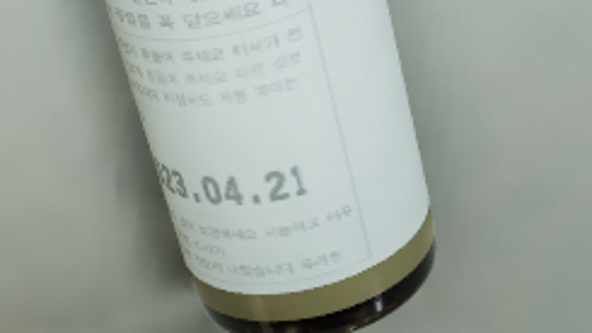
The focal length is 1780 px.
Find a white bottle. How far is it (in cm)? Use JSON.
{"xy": [303, 242], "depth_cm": 15.8}
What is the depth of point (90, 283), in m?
0.19
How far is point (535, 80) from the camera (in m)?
0.17
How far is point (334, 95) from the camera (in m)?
0.15
